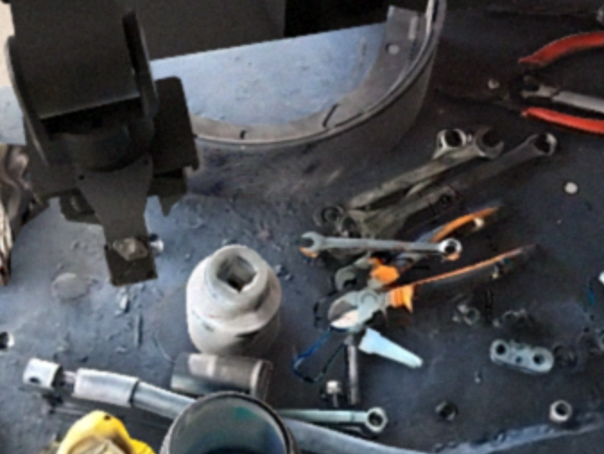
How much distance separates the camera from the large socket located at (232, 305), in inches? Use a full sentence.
The camera is separated from the large socket located at (232, 305) by 31.5 inches.
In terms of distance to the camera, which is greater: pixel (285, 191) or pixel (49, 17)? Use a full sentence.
Comparing pixel (49, 17) and pixel (285, 191), the more distant object is pixel (285, 191).
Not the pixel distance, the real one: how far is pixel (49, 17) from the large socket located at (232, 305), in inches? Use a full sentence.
A string stretched from pixel (49, 17) to the large socket located at (232, 305) would measure 9.3 inches.
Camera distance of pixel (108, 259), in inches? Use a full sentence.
The camera's distance to pixel (108, 259) comes out to 27.5 inches.
